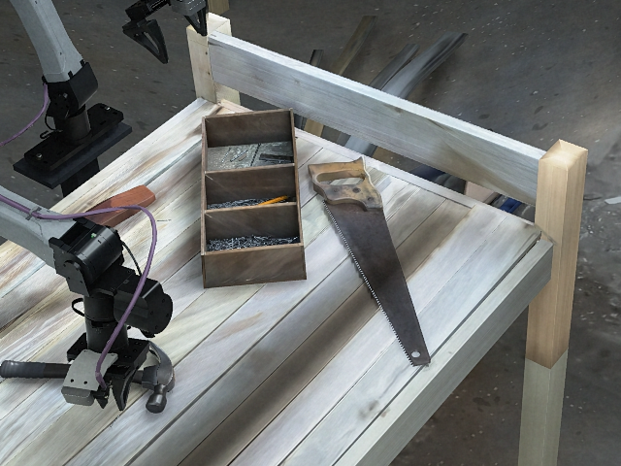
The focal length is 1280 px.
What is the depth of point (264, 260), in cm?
204.4
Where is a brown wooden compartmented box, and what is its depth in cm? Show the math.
Location: (272, 178)
Edge pixels: (200, 202), (299, 194)
Size in the image = sqrt((299 - 200)^2 + (202 - 194)^2) = 99 px
True size: about 16.5 cm
Distance from the camera = focal length * true size / size in the image = 1280 * 16.5 / 99 = 213.3 cm
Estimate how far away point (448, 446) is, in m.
3.359
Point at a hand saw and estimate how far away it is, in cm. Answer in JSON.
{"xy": [387, 284], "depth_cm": 204.4}
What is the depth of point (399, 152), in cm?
222.5
